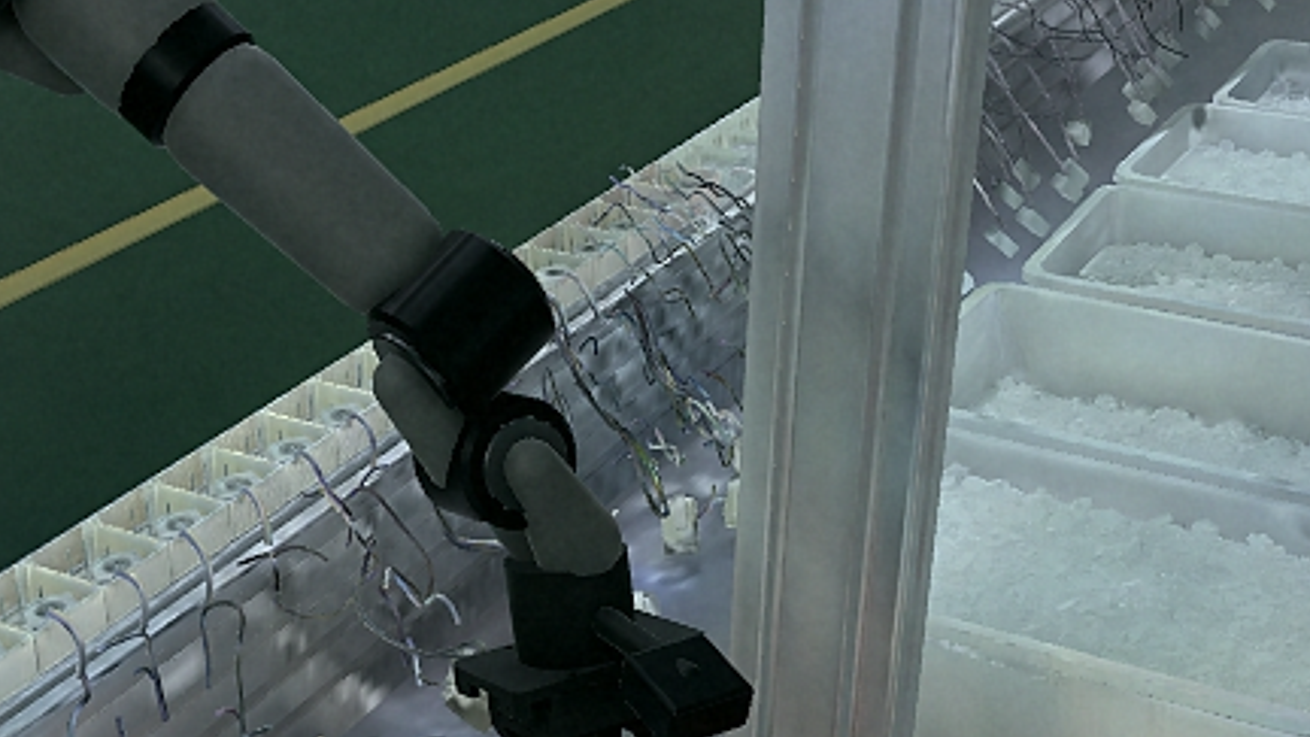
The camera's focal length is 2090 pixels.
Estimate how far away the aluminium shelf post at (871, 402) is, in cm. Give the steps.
Physical span ~ 8.9 cm
Endpoints: (742, 390), (948, 410)
Span in the image = sqrt((948 - 742)**2 + (410 - 390)**2) = 207 px
Distance = focal length * physical span / span in the image = 2090 * 8.9 / 207 = 89.9 cm
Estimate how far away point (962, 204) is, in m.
0.854
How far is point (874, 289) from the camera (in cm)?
86.2
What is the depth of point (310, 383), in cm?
118.8
